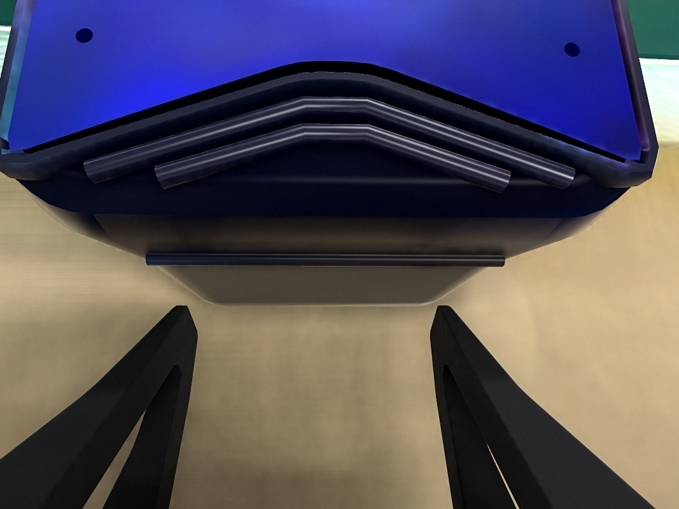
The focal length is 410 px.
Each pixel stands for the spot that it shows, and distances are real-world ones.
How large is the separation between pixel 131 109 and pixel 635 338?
0.677 ft

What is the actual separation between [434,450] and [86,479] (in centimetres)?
13.1

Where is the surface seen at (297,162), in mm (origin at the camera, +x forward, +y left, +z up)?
(77, 8, 17)

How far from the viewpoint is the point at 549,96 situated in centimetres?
8.1

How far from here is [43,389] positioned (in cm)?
15.8

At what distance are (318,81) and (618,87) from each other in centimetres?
6.0

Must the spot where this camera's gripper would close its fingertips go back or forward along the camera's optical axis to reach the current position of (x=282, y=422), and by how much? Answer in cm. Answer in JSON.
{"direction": "forward", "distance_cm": 4.7}

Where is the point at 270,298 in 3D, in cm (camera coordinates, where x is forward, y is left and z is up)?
(15.4, 2.6, -1.6)

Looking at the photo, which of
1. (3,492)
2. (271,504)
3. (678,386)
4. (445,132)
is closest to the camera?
(3,492)

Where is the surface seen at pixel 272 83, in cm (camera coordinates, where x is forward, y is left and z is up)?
(7.8, 1.3, 3.3)

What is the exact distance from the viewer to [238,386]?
16.4cm

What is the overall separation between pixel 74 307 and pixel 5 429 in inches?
1.98

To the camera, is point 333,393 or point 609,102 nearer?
point 609,102

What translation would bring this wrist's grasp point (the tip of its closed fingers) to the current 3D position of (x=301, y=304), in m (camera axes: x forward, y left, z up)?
(0.049, 0.008, -0.002)

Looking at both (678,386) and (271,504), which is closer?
(271,504)

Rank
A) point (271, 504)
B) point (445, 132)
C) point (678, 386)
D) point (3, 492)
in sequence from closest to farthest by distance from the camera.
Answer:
point (3, 492), point (445, 132), point (271, 504), point (678, 386)

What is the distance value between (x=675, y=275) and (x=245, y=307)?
0.192m

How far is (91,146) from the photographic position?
7.3 centimetres

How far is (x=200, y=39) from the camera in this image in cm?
7.9

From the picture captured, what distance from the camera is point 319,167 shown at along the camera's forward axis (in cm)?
7.7

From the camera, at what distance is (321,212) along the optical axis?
8.0cm

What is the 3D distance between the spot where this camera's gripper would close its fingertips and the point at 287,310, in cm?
6.0

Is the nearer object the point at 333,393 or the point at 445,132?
the point at 445,132

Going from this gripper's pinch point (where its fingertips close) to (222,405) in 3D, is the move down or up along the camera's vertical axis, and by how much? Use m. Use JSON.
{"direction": "down", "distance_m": 0.042}

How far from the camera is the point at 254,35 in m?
0.079

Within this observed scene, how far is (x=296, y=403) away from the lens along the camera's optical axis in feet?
0.536

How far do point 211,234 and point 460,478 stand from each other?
80mm
